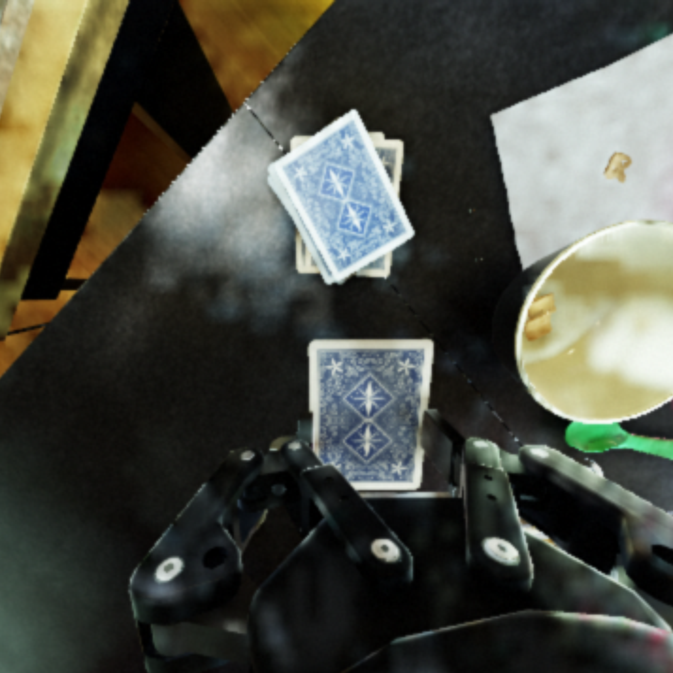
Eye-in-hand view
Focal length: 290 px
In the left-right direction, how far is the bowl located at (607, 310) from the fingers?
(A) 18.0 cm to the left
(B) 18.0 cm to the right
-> B
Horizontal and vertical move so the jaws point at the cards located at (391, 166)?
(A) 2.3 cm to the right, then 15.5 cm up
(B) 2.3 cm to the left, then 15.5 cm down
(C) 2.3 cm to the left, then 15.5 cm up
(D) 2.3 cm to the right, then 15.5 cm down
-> A
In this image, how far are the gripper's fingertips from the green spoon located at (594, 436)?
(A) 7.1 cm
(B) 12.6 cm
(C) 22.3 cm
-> C
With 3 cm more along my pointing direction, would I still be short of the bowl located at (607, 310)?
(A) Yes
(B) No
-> A
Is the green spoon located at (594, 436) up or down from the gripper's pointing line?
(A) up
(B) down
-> B
